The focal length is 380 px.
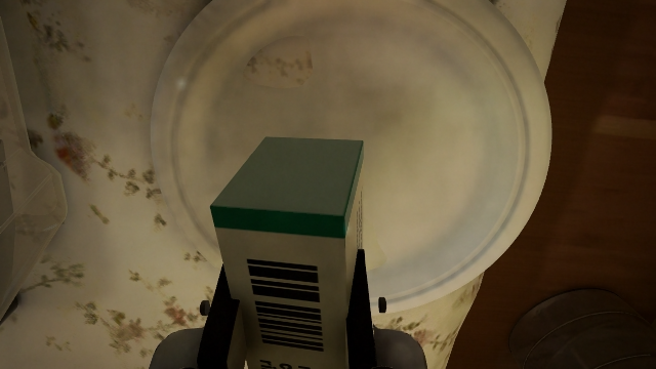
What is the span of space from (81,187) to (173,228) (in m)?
0.07

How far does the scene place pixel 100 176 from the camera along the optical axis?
285mm

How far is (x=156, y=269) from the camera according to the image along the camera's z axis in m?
0.32

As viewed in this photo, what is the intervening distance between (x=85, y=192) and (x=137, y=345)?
0.572 ft

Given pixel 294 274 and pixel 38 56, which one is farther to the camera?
pixel 38 56

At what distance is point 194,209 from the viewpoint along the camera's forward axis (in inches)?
10.50

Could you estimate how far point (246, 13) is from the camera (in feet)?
0.66

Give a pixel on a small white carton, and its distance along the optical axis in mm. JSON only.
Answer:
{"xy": [268, 208], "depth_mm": 85}

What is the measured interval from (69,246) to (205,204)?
0.468ft

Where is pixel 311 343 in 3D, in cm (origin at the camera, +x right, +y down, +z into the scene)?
(-0.5, 4.4, 10.4)

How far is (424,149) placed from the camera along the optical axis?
0.25 m

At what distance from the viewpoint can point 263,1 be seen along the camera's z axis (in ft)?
0.65

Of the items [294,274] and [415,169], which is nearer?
[294,274]

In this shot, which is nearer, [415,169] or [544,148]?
[544,148]

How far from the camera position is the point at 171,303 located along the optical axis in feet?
1.12

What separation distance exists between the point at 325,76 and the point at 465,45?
8.2cm

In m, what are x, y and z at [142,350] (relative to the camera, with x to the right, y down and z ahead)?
(-0.185, 0.165, 0.377)

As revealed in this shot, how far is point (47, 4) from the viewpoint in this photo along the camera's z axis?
22.5 centimetres
